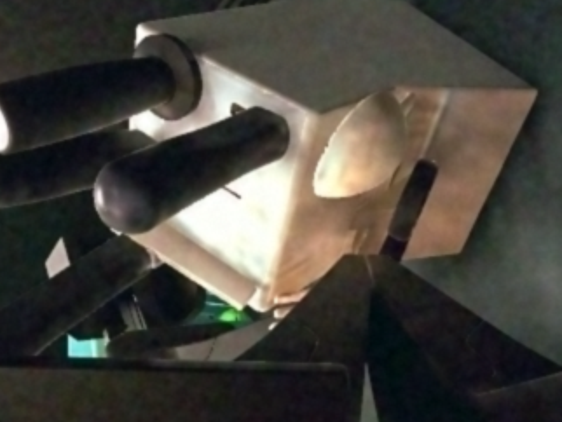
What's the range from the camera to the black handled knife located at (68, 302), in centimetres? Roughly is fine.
16 centimetres
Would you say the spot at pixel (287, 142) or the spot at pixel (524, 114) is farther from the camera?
The spot at pixel (524, 114)
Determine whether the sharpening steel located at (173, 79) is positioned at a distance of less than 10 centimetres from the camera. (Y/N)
N
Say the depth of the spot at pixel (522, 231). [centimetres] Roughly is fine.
21 centimetres
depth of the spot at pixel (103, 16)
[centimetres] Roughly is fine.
49 centimetres
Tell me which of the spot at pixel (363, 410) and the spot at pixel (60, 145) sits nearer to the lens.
The spot at pixel (60, 145)
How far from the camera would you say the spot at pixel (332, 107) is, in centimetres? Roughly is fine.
15 centimetres
